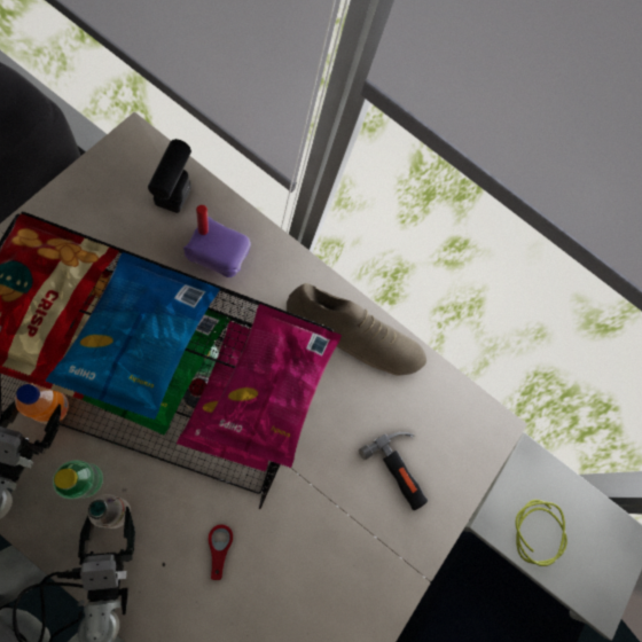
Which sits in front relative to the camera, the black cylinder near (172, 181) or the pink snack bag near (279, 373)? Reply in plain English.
The pink snack bag sits closer.

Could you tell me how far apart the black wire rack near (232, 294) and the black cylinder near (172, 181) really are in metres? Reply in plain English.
0.437 meters

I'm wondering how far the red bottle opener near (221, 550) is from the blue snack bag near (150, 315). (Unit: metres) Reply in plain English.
My estimate is 0.530 meters.

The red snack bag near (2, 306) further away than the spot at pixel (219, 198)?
no

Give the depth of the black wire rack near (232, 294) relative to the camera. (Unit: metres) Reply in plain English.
It's roughly 0.801 meters from the lens.

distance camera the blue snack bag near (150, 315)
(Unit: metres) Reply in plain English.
Roughly 0.740 meters.

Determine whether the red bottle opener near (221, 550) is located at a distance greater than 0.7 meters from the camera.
yes

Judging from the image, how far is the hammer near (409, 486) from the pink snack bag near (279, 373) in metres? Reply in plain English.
approx 0.504 meters

